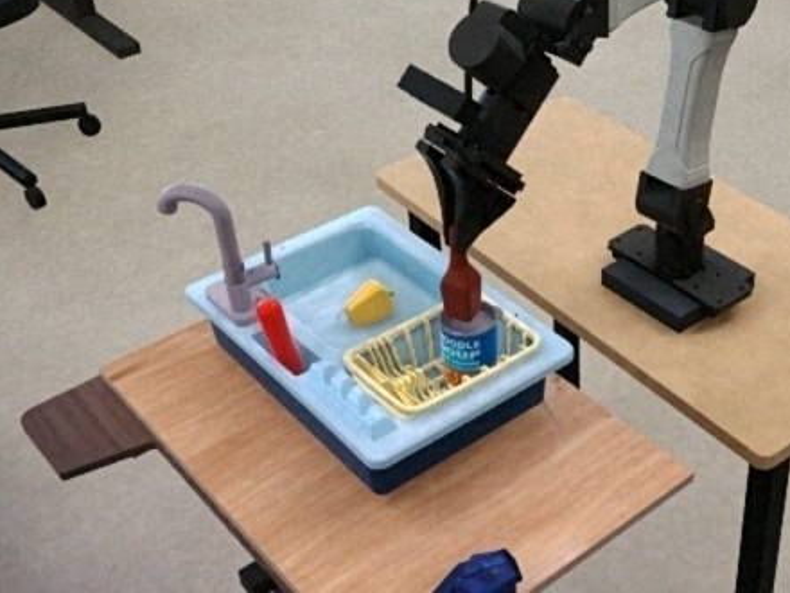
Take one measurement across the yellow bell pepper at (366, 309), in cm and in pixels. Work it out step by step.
Actual span ≈ 5.9 cm
Edges: (352, 324), (387, 289)
Span in the image = sqrt((387 - 352)^2 + (324 - 289)^2) = 49 px
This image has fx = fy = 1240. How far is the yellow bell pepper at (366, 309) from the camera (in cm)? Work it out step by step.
Depth = focal length * actual span / span in the image = 1240 * 5.9 / 49 = 149.3 cm
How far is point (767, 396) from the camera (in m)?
1.445
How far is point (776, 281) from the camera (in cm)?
162.8
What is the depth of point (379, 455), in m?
1.218
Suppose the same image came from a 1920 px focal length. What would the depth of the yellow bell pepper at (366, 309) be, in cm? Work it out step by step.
Depth = focal length * actual span / span in the image = 1920 * 5.9 / 49 = 231.2 cm
